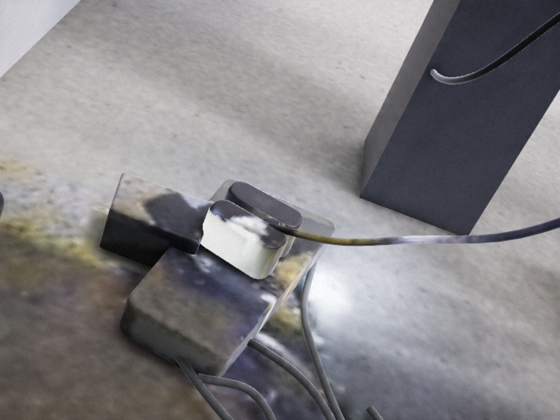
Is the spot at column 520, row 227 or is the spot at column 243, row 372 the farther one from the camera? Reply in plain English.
Of the pair the spot at column 520, row 227 and the spot at column 243, row 372, the one farther out is the spot at column 520, row 227.
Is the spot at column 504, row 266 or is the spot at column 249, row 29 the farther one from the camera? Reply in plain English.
Of the pair the spot at column 504, row 266 and the spot at column 249, row 29, the one farther out is the spot at column 249, row 29.
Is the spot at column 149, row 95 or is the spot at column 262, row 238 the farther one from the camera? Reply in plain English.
Of the pair the spot at column 149, row 95 and the spot at column 262, row 238, the one farther out is the spot at column 149, row 95.
